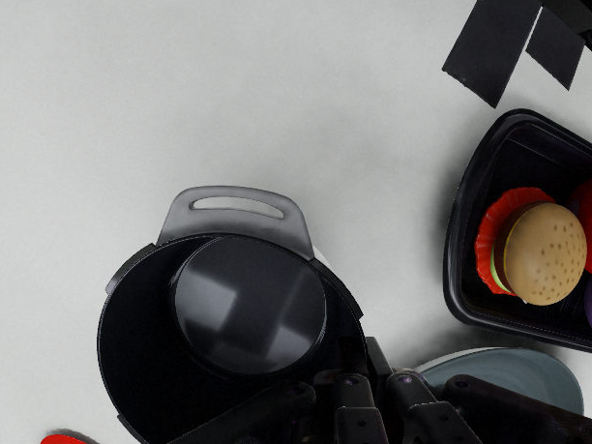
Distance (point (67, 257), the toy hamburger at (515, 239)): 31.5 cm
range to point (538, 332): 24.3 cm
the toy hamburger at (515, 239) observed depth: 21.0 cm
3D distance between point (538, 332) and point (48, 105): 40.7 cm
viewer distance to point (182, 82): 24.7 cm
